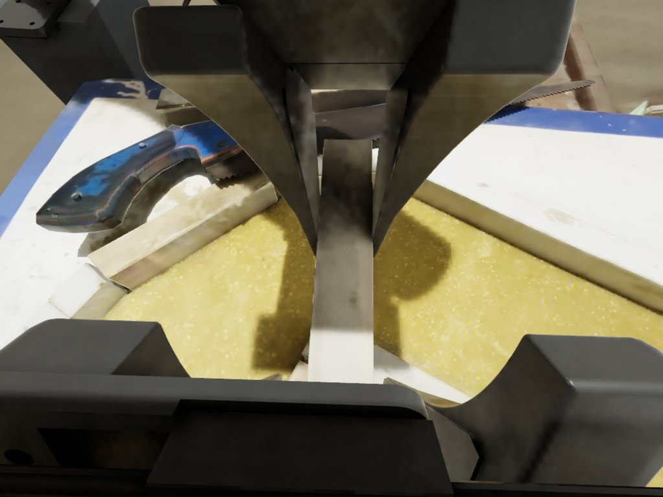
Query: What's the depth to the spot at pixel column 355, row 369, in cm?
Result: approx. 12.3 cm
Query: What's the depth to the hand saw at pixel column 107, row 204, in cm?
Result: approx. 21.5 cm
Query: What's the depth to the light wooden block at pixel column 328, row 354, in cm?
Result: approx. 12.6 cm
Query: What's the depth to the spot at pixel column 480, row 418, in cm?
Result: approx. 6.2 cm
Query: What's the depth to the spot at pixel column 618, row 37, in cm?
Result: approx. 133.6 cm
